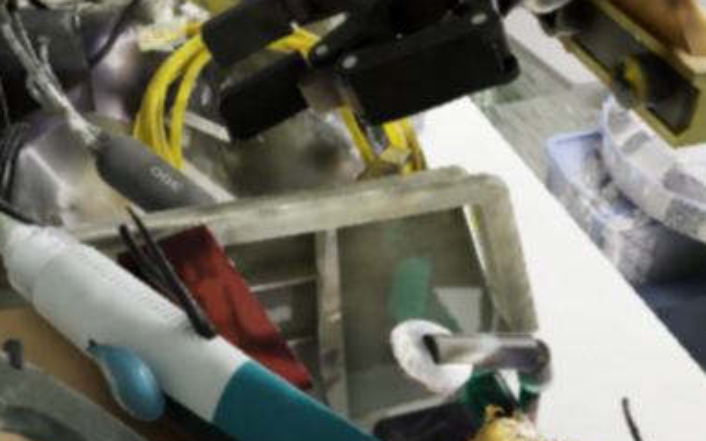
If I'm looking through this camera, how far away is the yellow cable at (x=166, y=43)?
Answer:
41.7 cm.
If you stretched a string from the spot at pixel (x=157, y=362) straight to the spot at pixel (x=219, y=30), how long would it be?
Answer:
18.6 cm.
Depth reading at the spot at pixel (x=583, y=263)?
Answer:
55.3 cm.
